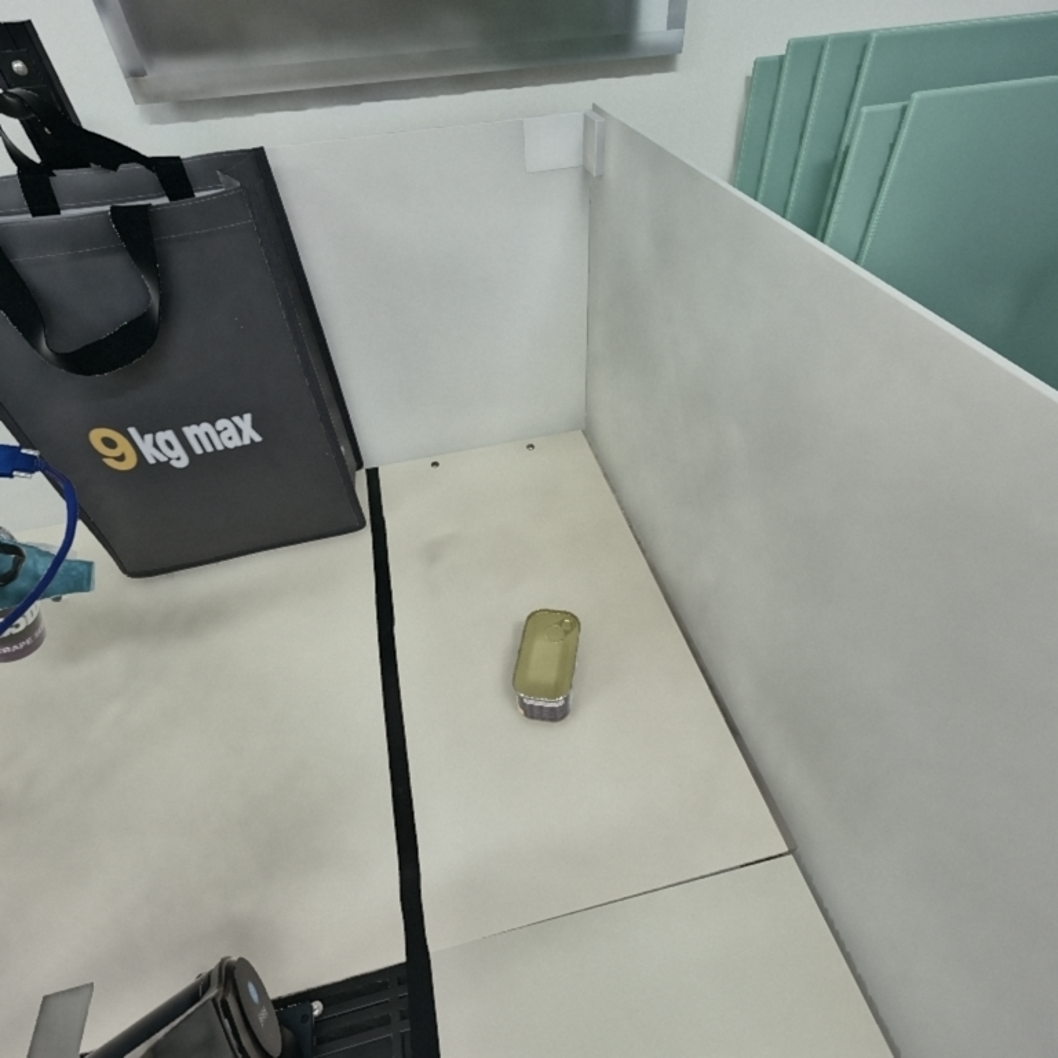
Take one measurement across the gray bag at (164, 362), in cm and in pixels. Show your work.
True size ~ 42.9 cm
Edges: (116, 140), (208, 564)
Size in pixels = sqrt((208 - 116)**2 + (564 - 140)**2) = 434 px
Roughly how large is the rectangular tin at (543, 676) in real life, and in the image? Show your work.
True size ~ 10.8 cm
Edges: (537, 720), (553, 609)
Size in pixels = sqrt((553 - 537)**2 + (720 - 609)**2) = 112 px
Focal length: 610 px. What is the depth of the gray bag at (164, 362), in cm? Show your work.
Distance = focal length * true size / size in pixels = 610 * 42.9 / 434 = 60.3 cm
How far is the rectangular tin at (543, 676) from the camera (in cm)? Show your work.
Distance = focal length * true size / size in pixels = 610 * 10.8 / 112 = 58.8 cm
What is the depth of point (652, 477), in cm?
66.5
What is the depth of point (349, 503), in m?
0.744
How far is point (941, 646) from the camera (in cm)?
30.0
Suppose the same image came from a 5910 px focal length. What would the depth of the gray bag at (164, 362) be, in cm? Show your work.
Distance = focal length * true size / size in pixels = 5910 * 42.9 / 434 = 584.2 cm
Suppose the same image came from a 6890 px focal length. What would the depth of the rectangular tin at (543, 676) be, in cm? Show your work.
Distance = focal length * true size / size in pixels = 6890 * 10.8 / 112 = 664.4 cm
